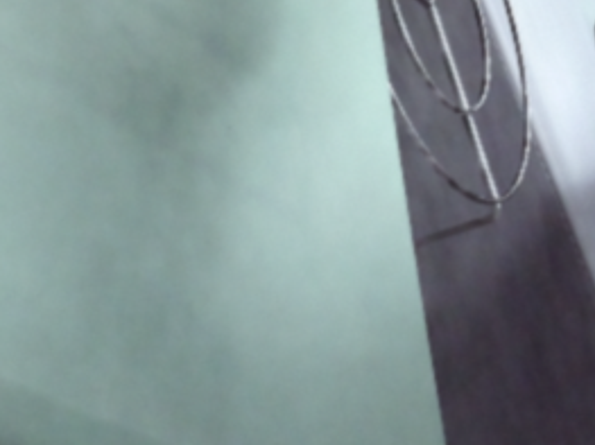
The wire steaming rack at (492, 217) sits 96 cm from the camera.
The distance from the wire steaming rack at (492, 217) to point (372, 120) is 23 cm.
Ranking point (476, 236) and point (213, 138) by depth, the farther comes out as point (476, 236).
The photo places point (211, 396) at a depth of 63 cm.
